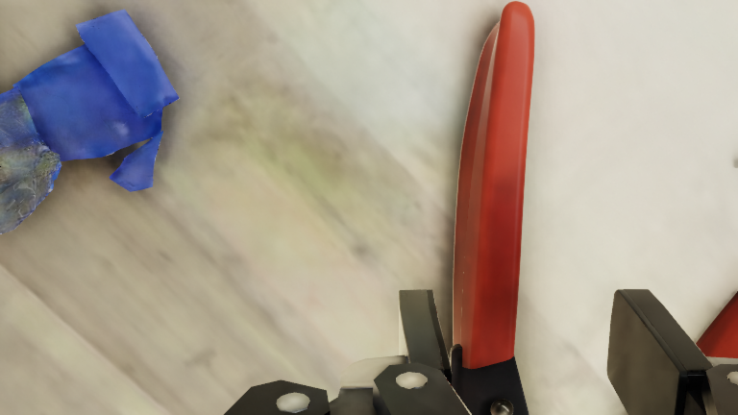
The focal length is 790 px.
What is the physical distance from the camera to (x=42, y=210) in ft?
0.656

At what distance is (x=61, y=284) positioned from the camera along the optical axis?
205 millimetres

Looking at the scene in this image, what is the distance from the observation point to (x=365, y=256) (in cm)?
20.4

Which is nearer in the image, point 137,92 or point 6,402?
point 137,92

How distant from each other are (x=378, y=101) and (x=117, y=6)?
0.066 meters

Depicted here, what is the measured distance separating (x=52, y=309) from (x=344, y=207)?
0.267ft

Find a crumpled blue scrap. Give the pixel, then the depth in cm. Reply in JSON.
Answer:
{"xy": [91, 112], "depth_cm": 18.5}

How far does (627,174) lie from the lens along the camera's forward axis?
0.655 feet

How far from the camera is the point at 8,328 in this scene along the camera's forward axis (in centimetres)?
20.8

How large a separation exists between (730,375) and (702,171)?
0.282 ft

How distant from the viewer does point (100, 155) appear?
0.189 meters

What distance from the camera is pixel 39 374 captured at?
8.35 inches

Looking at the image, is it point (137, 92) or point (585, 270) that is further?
point (585, 270)

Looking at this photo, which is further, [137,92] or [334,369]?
[334,369]

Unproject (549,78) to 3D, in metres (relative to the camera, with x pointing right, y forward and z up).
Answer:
(0.044, 0.193, 0.031)

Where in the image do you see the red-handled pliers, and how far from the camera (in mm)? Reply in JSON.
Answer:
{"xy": [493, 183], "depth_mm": 184}

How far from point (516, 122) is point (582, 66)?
0.087ft

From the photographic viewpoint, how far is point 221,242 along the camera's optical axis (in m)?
0.203

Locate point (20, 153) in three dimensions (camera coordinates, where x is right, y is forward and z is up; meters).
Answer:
(-0.080, 0.182, 0.012)
